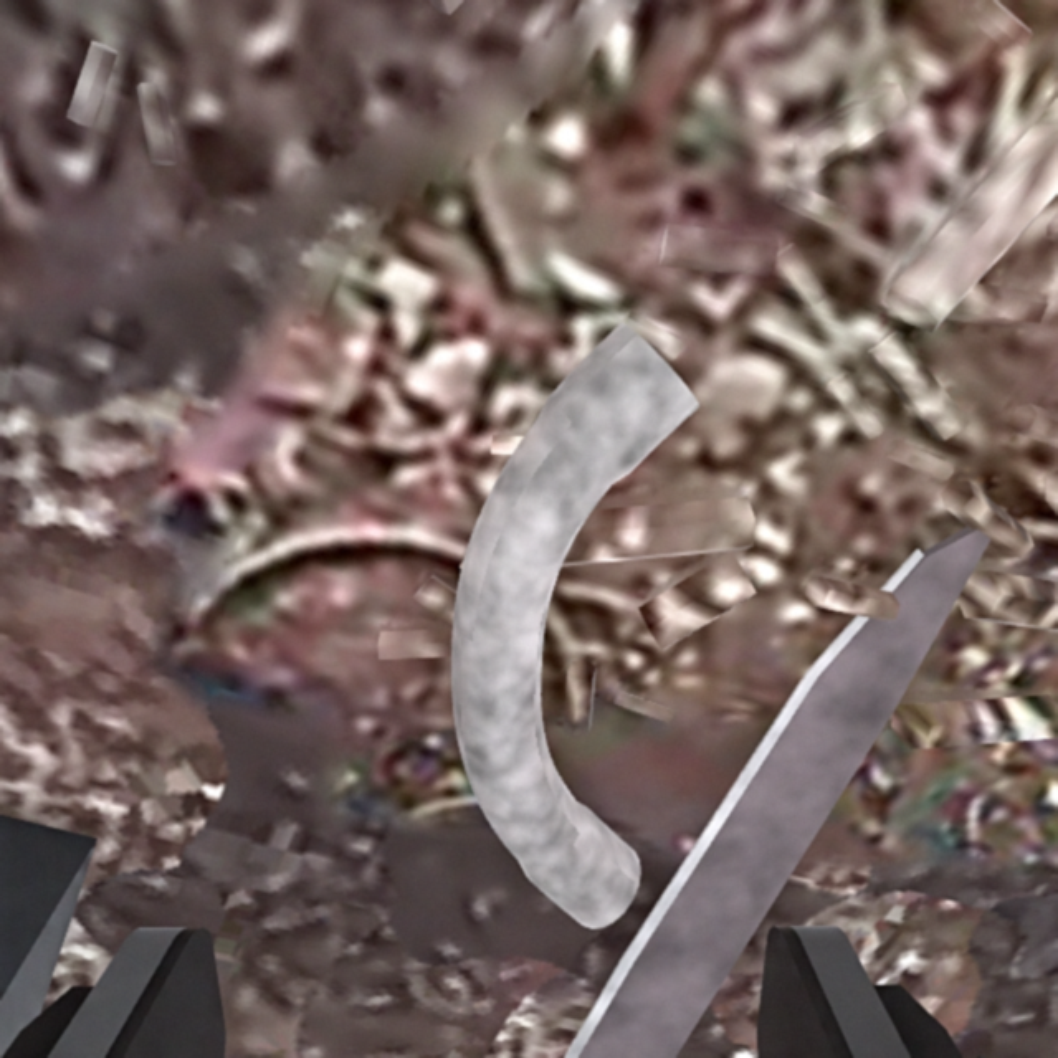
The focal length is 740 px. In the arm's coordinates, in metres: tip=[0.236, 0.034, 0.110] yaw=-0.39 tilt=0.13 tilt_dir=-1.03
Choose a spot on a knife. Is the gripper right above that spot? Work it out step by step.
Knife: pixel (807, 759)
Spot straight below the gripper: (470, 653)
Offset right in the picture ≈ 0.083 m
Offset up in the picture ≈ -0.042 m
Picture right, in the arm's axes = (cos(yaw), sin(yaw)) = (cos(-0.39), sin(-0.39)) = (0.925, -0.380)
Picture up, in the arm's axes = (-sin(yaw), cos(yaw)) = (0.380, 0.925)
Move = offset right × picture right + offset up × picture up = 0.083 × (0.925, -0.380) + (-0.042) × (0.380, 0.925) = (0.061, -0.070) m
Target = tip + move = (0.236, 0.034) + (0.061, -0.070) = (0.297, -0.036) m
Length of the move = √(0.061² + (-0.070)²) = 0.093 m
Lined up (within 0.02 m)? 0.093 ≥ 0.02, so no
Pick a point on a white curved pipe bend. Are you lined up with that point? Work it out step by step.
White curved pipe bend: pixel (561, 490)
Spot straight below the gripper: (470, 653)
Offset right in the picture ≈ 0.018 m
Offset up in the picture ≈ 0.035 m
Picture right, in the arm's axes = (cos(yaw), sin(yaw)) = (cos(-0.39), sin(-0.39)) = (0.925, -0.380)
Picture up, in the arm's axes = (-sin(yaw), cos(yaw)) = (0.380, 0.925)
Move = offset right × picture right + offset up × picture up = 0.018 × (0.925, -0.380) + 0.035 × (0.380, 0.925) = (0.030, 0.026) m
Target = tip + move = (0.236, 0.034) + (0.030, 0.026) = (0.266, 0.060) m
Length of the move = √(0.030² + 0.026²) = 0.040 m
Lined up (within 0.02 m)? 0.040 ≥ 0.02, so no
